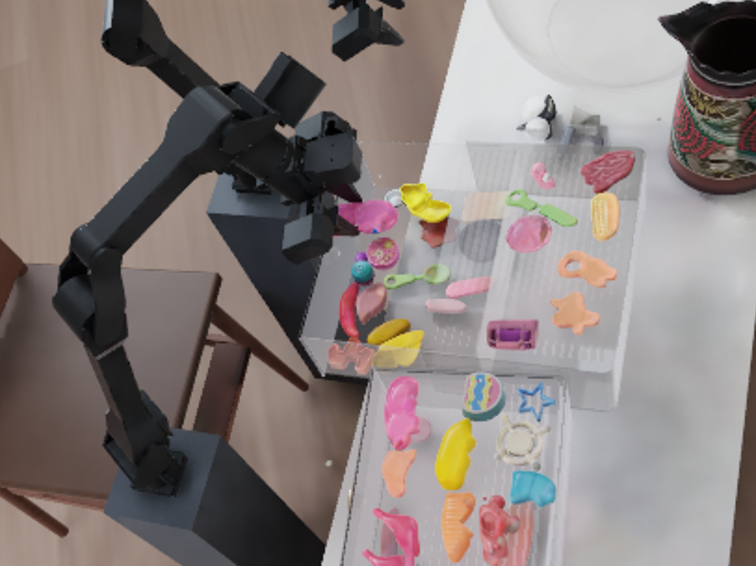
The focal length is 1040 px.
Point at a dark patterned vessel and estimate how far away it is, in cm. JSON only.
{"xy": [706, 123], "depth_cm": 131.0}
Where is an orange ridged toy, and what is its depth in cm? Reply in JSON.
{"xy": [452, 520], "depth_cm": 117.5}
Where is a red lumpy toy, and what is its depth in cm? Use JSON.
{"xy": [498, 544], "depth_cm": 114.5}
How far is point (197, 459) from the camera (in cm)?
146.4
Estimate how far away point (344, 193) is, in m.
1.272
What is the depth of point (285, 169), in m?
1.161
